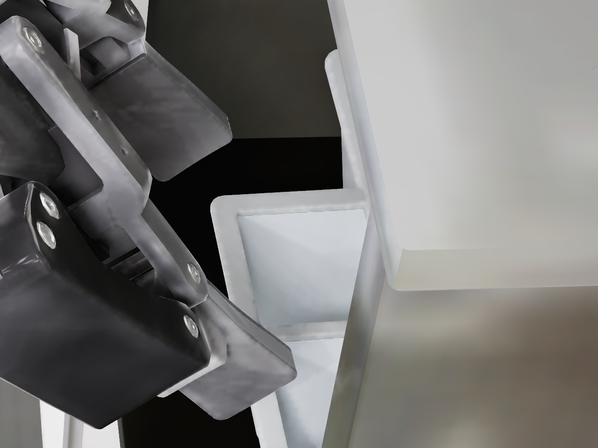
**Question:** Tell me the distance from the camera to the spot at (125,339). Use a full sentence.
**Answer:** Relative to the camera, the spot at (125,339) sits at a depth of 42 centimeters.

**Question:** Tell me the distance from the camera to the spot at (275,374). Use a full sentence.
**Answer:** Relative to the camera, the spot at (275,374) sits at a depth of 49 centimeters.

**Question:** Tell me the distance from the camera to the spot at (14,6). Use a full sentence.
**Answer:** Relative to the camera, the spot at (14,6) sits at a depth of 45 centimeters.

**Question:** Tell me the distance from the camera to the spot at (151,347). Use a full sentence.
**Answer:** Relative to the camera, the spot at (151,347) sits at a depth of 43 centimeters.

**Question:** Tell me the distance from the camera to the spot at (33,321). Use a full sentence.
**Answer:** Relative to the camera, the spot at (33,321) sits at a depth of 41 centimeters.

